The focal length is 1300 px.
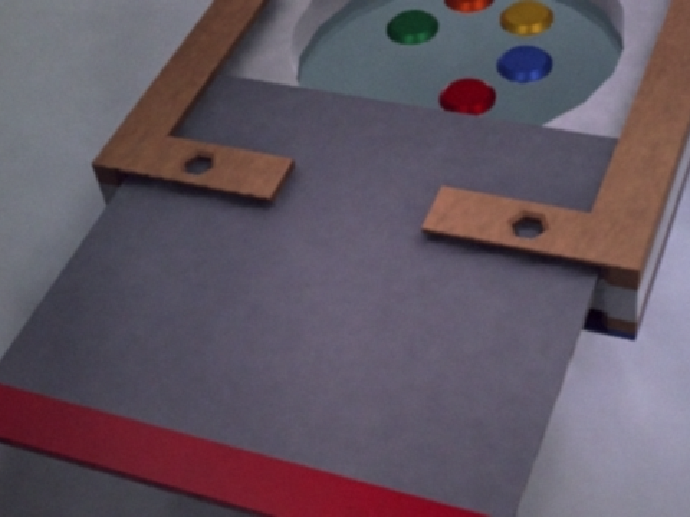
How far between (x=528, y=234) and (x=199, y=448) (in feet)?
0.304

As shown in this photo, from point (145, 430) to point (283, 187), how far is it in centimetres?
7.7

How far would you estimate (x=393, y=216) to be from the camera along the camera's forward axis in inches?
12.56

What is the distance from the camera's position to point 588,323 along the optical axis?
31.2cm

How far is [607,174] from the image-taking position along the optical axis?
314 mm

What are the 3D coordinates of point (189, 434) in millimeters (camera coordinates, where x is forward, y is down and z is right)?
(283, 38, -34)

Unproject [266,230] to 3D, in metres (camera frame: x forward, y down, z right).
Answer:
(0.322, -0.007, -0.019)

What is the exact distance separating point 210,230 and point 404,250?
0.050m

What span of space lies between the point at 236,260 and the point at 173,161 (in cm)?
3.8

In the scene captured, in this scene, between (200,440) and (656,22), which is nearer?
(200,440)

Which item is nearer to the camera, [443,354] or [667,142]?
[443,354]

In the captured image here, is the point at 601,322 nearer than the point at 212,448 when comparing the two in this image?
No

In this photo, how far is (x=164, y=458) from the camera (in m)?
0.280

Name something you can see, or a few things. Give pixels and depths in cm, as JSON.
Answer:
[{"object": "wooden-framed board", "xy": [657, 81], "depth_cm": 33.6}]

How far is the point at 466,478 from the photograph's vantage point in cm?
26.6

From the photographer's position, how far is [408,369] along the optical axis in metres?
0.287

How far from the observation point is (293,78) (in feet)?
1.203

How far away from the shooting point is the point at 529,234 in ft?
1.013
